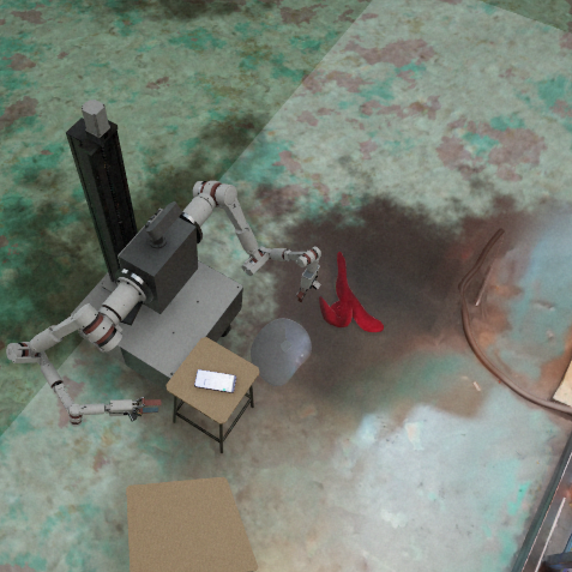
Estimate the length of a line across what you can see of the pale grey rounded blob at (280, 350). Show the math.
True size ≈ 25.9 cm
Edges: (259, 332), (299, 366)
Size in pixels = √((299 - 259)² + (366 - 332)²) = 52 px
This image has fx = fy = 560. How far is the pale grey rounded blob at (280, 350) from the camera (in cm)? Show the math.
Distance from the camera = focal length × true size / size in pixels = 560 × 25.9 / 52 = 278.9 cm
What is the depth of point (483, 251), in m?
2.994
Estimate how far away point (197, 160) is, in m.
3.404
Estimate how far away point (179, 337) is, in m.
2.441
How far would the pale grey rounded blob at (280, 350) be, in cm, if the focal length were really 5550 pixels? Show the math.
Distance from the camera = focal length × true size / size in pixels = 5550 × 25.9 / 52 = 2764.3 cm
